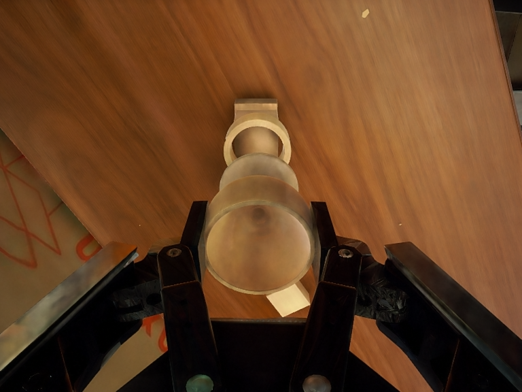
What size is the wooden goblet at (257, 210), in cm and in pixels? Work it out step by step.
Physical size ≈ 7.0 cm
Endpoints: (254, 152), (262, 294)
Apparent size = √((262 - 254)² + (294 - 152)²) = 142 px
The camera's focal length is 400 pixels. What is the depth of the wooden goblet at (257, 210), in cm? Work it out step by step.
Depth = focal length × physical size / apparent size = 400 × 7.0 / 142 = 19.7 cm
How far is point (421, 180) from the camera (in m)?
0.312
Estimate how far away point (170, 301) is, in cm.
10.9
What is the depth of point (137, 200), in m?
0.320
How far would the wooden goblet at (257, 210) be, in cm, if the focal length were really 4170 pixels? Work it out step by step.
Depth = focal length × physical size / apparent size = 4170 × 7.0 / 142 = 205.6 cm
